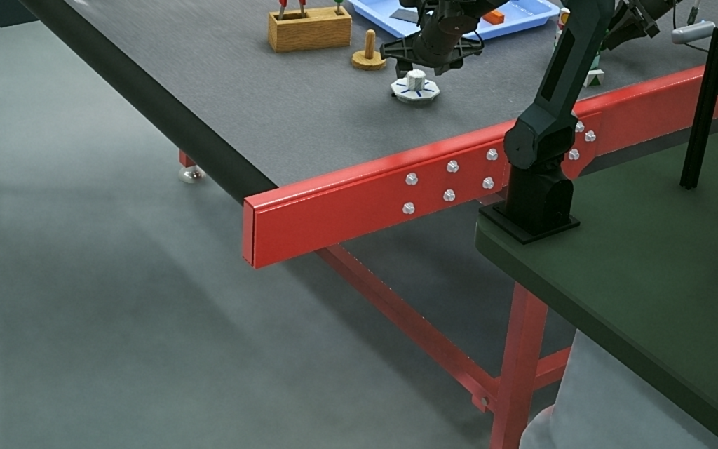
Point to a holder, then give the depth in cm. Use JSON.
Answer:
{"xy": [285, 34], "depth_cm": 234.3}

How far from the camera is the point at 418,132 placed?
2.146 m

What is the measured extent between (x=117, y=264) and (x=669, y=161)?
1477mm

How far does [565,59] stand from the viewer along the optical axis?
183.7cm

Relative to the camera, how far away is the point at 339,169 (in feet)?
6.664

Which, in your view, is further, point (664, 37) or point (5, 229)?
point (5, 229)

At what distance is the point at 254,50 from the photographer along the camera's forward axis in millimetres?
2362

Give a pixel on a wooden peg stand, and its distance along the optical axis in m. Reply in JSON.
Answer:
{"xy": [364, 60], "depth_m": 2.327}

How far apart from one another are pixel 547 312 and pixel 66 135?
143.1 cm

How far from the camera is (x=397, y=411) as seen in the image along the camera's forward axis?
2.802 metres

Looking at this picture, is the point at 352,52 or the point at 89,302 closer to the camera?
the point at 352,52

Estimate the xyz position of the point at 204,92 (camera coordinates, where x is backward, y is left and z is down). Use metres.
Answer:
(-2.216, 0.255, -0.218)

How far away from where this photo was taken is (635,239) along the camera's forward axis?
6.517 ft

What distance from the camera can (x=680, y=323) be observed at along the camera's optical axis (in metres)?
1.813

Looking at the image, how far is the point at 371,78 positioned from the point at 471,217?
1.224 meters

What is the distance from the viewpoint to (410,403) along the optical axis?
9.276 ft

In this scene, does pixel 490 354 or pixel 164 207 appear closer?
pixel 490 354

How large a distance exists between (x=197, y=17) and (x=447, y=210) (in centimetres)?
120.6

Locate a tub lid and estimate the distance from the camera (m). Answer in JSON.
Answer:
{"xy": [411, 89], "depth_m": 2.231}

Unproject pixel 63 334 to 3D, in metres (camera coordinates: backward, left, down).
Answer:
(-2.946, 0.648, 0.240)
